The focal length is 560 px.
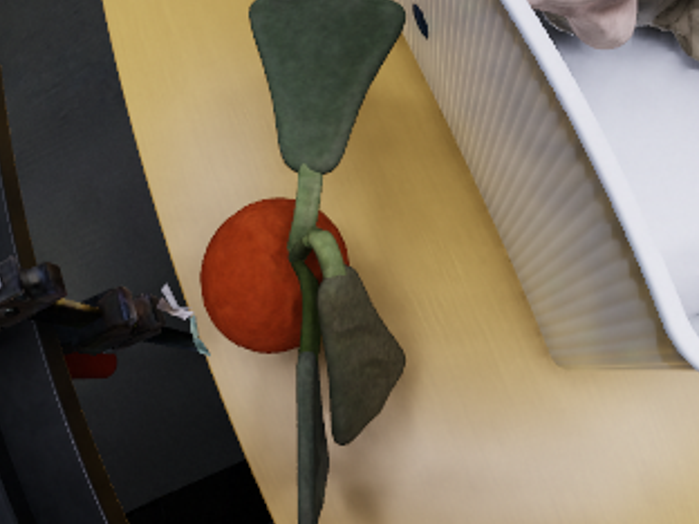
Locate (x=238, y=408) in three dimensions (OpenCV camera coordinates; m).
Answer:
(-0.061, 0.077, 0.290)

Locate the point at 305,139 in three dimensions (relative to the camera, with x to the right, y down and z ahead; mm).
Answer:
(-18, -48, 218)

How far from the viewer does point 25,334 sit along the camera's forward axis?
22.8 cm

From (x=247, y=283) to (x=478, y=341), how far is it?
0.419 ft

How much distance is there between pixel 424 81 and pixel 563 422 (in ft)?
0.69

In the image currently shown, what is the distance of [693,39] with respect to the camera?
29.2 centimetres

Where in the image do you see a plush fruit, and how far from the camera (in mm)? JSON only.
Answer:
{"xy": [319, 77], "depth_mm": 211}

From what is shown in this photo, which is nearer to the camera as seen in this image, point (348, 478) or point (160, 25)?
point (348, 478)

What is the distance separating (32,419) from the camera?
21.9 cm

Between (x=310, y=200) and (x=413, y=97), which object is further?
(x=413, y=97)

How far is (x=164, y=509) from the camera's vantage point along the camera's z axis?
1.272 ft

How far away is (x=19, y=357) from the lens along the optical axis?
226 mm

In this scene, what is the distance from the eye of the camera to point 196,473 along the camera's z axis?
101.1 cm

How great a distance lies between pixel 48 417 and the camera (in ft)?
0.71

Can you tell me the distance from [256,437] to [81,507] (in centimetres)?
10.4

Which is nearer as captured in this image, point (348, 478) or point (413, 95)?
point (348, 478)

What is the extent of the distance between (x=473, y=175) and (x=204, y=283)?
0.15 m

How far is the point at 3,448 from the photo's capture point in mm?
213
